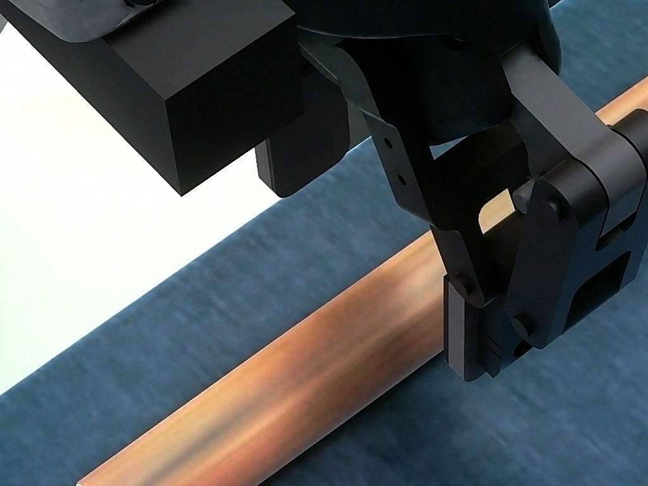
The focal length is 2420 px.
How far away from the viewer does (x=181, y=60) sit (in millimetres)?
363

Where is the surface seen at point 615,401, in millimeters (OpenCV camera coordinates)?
(69, 38, 575)

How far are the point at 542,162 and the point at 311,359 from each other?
0.127 m

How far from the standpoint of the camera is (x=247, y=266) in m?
0.601

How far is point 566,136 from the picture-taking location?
17.08 inches

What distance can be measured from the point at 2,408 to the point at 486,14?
0.206m

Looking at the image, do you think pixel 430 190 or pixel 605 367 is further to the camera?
pixel 605 367

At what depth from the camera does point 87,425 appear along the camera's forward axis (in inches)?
22.71

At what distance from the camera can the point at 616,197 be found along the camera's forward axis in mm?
431

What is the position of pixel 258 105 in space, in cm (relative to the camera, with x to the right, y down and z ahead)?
(-1.0, -2.1, 37.7)

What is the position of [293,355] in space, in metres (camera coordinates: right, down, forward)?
(-0.007, 0.026, 0.556)

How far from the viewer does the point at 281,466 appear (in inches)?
21.98

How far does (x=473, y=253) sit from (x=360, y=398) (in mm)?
92

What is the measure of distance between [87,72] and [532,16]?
0.300 ft

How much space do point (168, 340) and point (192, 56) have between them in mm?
232

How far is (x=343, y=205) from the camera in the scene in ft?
2.002

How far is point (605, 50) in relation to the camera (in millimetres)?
634

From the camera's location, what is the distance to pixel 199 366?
23.03 inches

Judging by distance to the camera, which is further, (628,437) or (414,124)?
(628,437)

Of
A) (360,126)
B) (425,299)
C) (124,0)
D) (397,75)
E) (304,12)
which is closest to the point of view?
(124,0)

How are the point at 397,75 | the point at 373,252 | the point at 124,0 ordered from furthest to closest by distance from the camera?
the point at 373,252 → the point at 397,75 → the point at 124,0

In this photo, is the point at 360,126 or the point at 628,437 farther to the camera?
the point at 360,126

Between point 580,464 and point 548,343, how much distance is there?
0.100m
